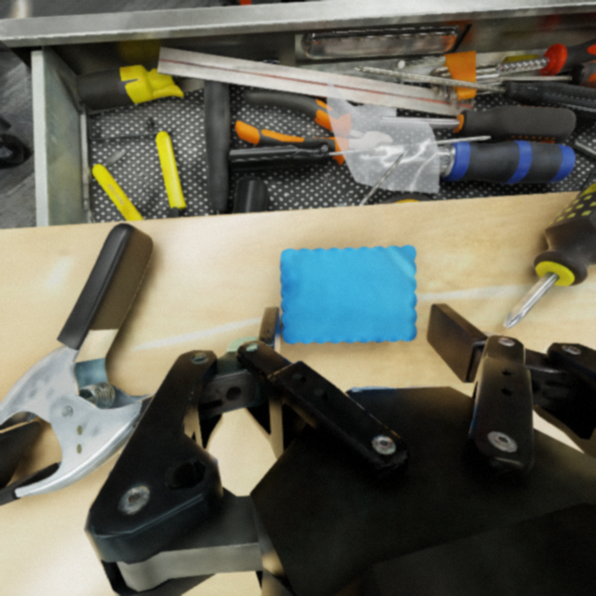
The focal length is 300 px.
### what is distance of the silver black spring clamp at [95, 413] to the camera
approximately 13.6cm

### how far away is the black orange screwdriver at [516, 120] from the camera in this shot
approximately 26.8cm

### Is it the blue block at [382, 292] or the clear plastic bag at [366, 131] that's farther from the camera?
the clear plastic bag

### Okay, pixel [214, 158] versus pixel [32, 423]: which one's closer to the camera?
pixel [32, 423]

